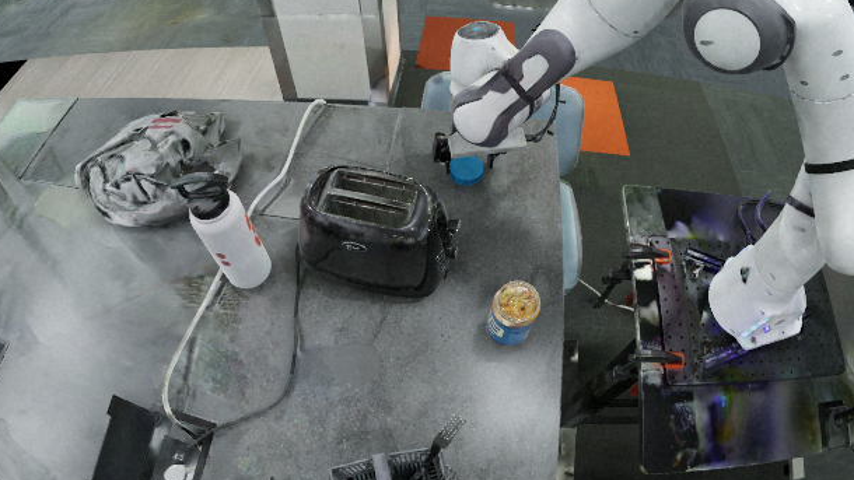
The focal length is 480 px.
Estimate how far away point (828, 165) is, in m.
0.384
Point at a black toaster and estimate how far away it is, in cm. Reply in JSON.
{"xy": [364, 205], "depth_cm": 77.5}
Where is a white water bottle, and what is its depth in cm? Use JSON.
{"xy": [234, 245], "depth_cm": 76.0}
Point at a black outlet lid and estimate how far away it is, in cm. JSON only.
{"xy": [123, 447], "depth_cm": 64.0}
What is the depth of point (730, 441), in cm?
58.3
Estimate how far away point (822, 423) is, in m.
0.542
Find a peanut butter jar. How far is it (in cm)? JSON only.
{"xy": [506, 312], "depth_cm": 69.1}
